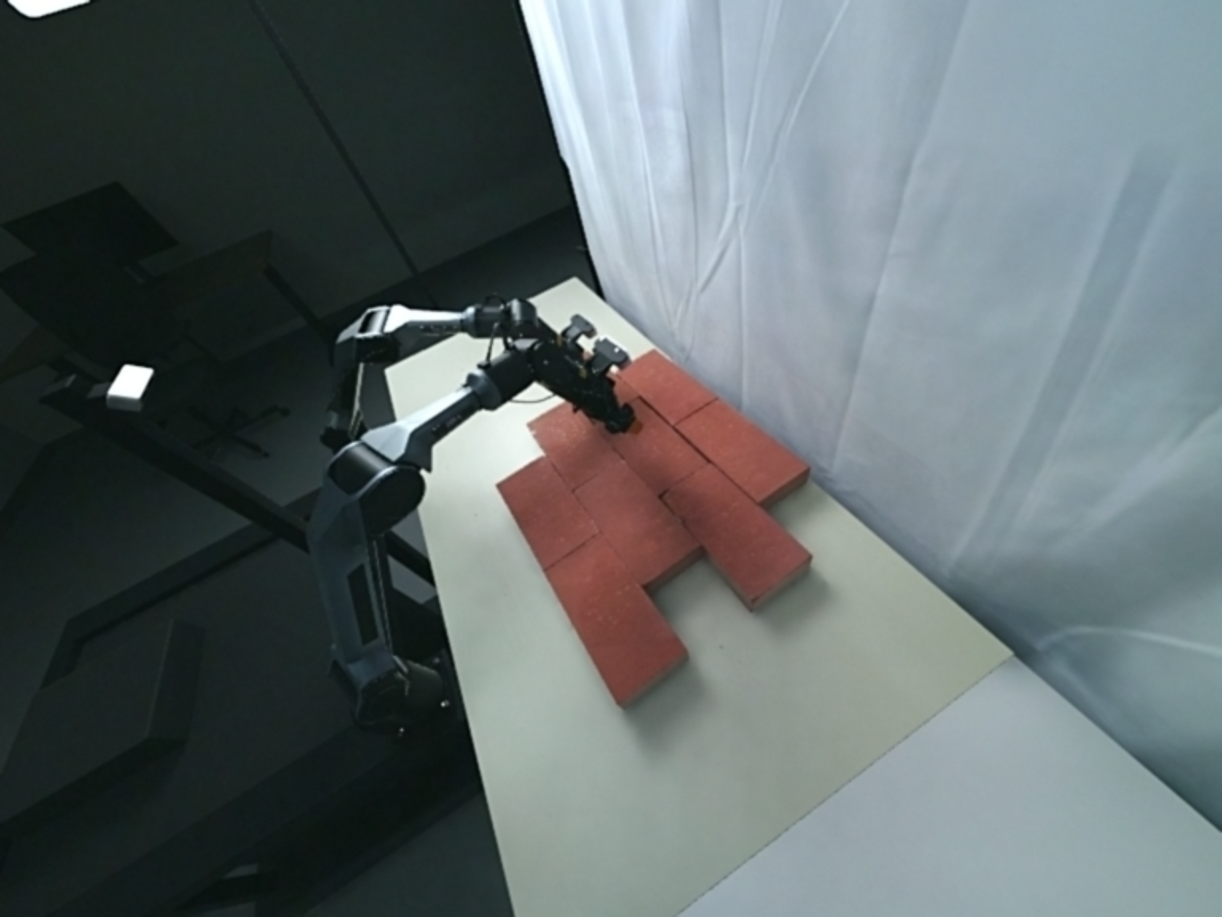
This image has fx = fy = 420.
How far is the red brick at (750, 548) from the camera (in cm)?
68.6
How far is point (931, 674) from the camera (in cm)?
54.7
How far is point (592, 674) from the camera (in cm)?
63.7
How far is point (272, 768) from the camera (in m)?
0.67
